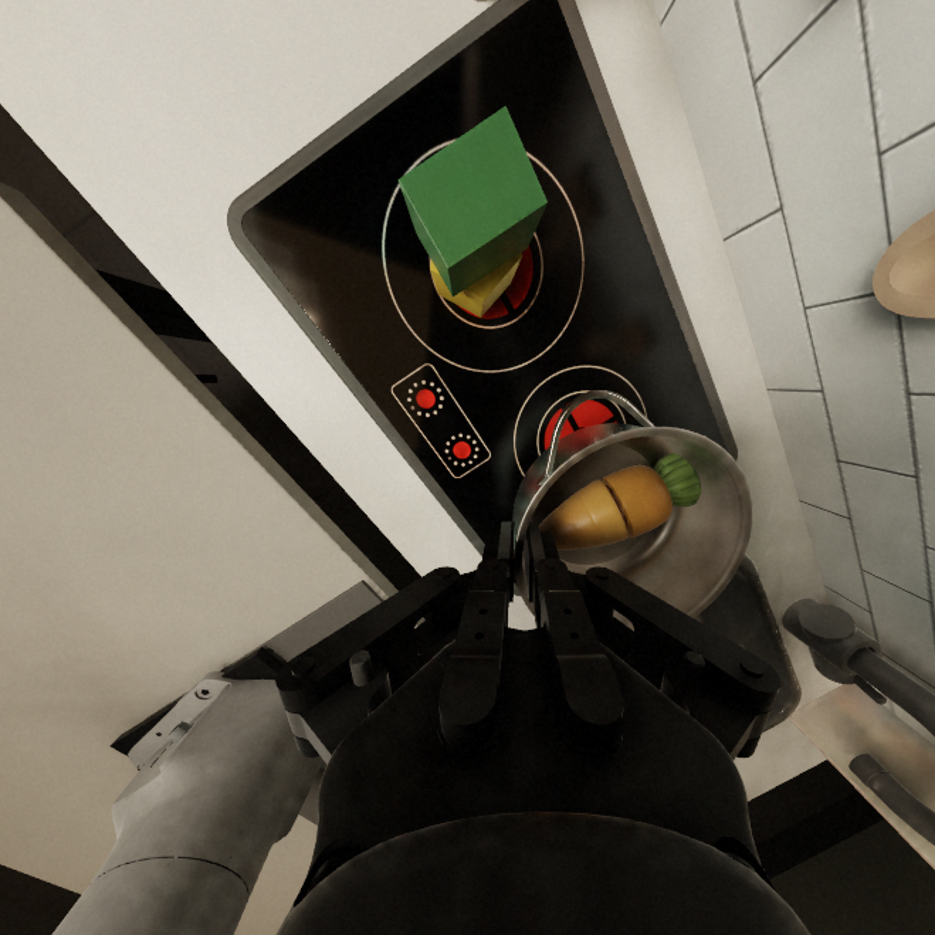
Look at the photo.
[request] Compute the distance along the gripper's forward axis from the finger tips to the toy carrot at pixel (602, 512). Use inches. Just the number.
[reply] 0.3
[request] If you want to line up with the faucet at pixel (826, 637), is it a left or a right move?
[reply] right
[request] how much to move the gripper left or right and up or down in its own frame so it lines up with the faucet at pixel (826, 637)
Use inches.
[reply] right 9.6; down 4.5
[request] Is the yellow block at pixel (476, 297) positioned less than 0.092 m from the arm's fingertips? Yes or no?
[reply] no
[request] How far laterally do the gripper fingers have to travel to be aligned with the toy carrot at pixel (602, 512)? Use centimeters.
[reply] right 4.3
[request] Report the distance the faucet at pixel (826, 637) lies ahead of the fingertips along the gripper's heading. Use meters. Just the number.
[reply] 0.051
